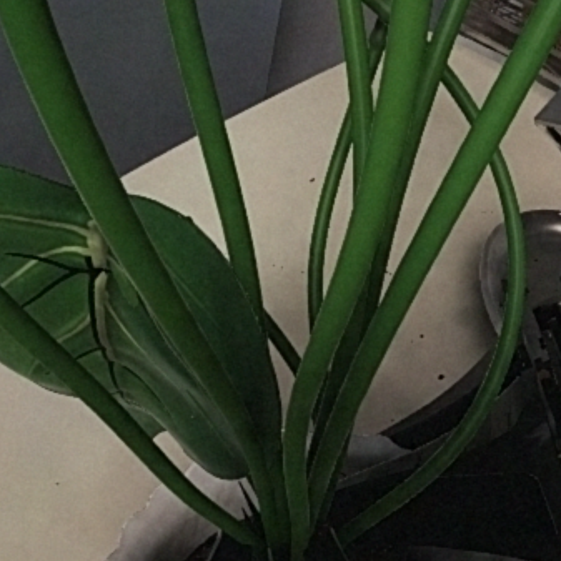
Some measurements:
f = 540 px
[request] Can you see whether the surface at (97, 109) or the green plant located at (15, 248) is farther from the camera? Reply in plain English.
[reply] The surface at (97, 109) is more distant.
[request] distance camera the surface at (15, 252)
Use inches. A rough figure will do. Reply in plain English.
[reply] Estimated at 3 inches.
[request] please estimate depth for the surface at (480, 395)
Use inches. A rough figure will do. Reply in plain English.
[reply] It's roughly 3 inches from the lens.
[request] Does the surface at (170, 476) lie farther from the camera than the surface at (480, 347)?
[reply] no
